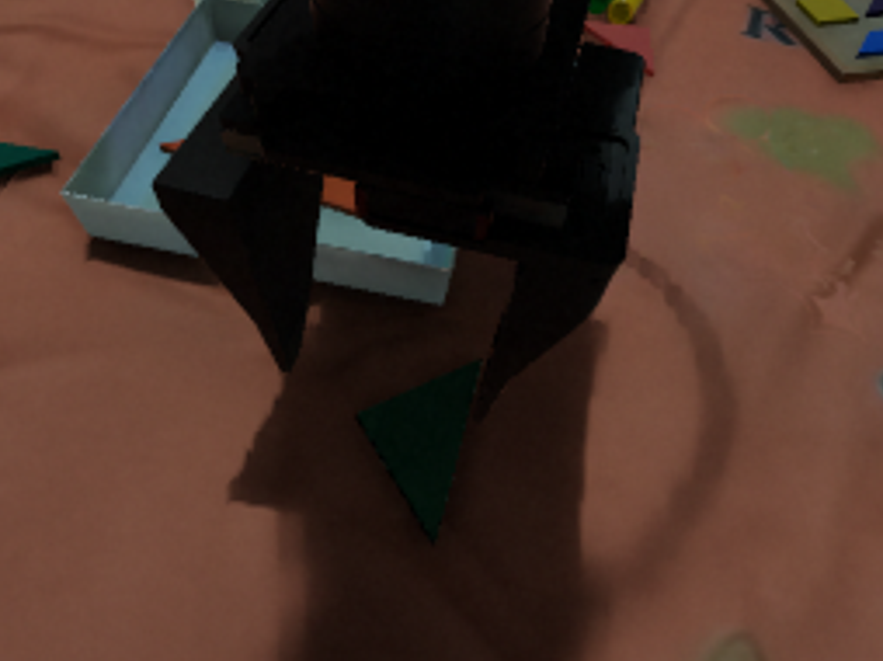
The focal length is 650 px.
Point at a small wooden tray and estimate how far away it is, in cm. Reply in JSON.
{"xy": [829, 50], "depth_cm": 40.4}
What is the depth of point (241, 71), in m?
0.145
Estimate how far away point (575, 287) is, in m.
0.150
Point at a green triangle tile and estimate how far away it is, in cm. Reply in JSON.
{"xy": [429, 422], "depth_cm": 24.7}
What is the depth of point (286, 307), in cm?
20.2
